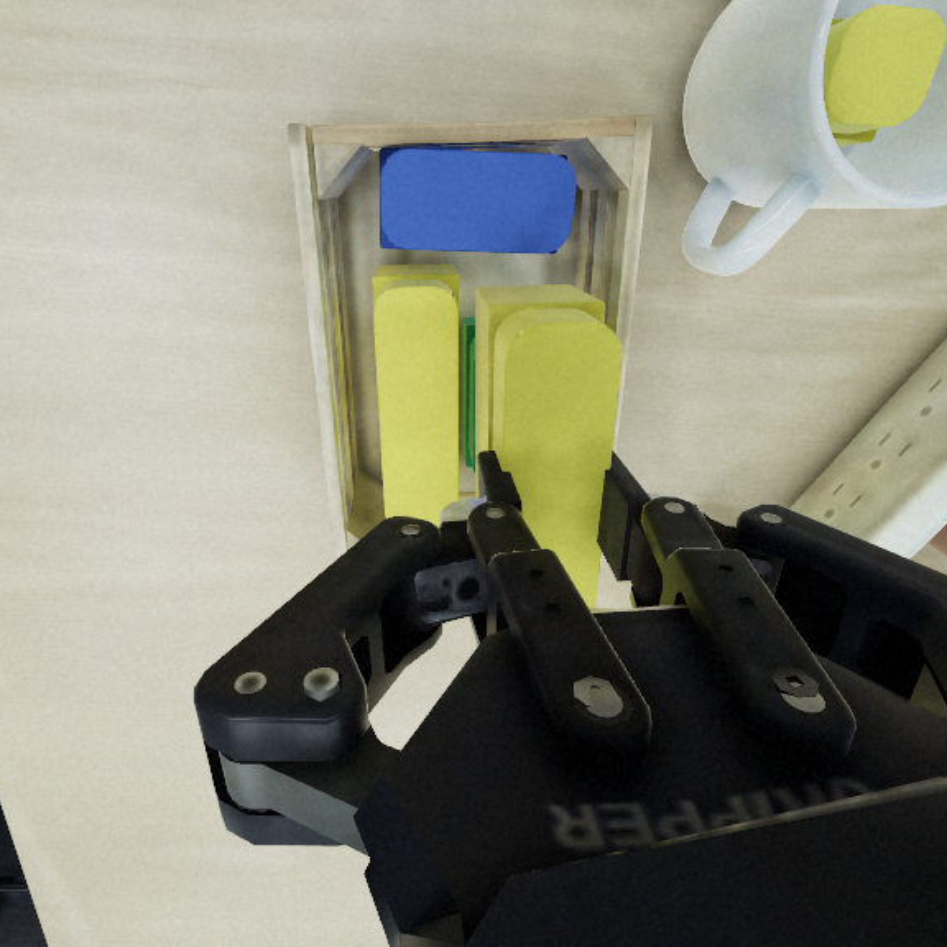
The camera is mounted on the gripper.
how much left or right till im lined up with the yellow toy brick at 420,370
left 3.5 centimetres
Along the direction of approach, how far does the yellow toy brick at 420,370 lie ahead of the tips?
around 4.4 centimetres
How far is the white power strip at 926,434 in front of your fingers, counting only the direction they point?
around 7.6 centimetres
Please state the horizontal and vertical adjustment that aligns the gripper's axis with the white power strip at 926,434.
right 18.1 centimetres / down 1.6 centimetres
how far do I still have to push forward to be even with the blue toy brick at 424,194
around 4.3 centimetres
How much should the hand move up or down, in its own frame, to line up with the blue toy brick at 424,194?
up 7.6 centimetres
